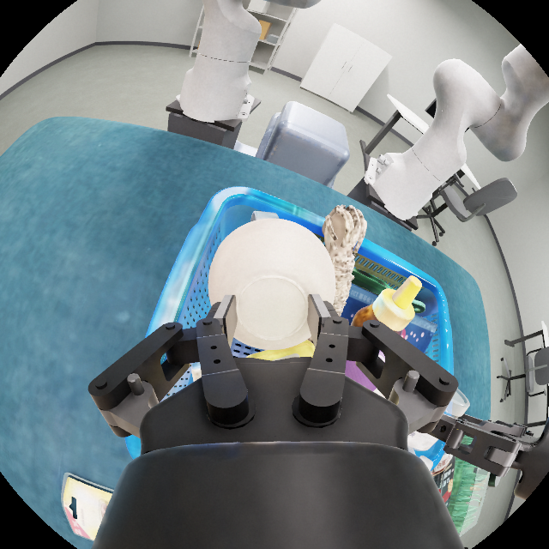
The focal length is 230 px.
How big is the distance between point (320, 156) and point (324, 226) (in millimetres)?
403

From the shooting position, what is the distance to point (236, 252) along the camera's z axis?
159 mm

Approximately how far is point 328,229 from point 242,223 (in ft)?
0.301

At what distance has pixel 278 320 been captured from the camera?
0.160 m

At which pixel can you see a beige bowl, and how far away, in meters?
(256,271), 0.151 meters

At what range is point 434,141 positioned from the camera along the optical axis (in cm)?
34.0

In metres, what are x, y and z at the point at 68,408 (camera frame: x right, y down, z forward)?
(-0.226, 0.147, 0.153)

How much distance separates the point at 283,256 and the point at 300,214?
3.85 inches

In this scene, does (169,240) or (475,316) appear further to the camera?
(475,316)

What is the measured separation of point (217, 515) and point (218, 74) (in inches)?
20.10

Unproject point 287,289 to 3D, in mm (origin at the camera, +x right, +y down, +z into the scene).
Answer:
(9, 10, 153)

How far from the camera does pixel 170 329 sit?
0.103m

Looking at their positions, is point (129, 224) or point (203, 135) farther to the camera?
point (203, 135)

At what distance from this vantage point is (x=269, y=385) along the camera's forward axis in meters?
0.072

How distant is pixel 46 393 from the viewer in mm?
146

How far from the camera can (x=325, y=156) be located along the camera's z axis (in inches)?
20.92

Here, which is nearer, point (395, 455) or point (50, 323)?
point (395, 455)

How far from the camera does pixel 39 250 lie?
0.651ft
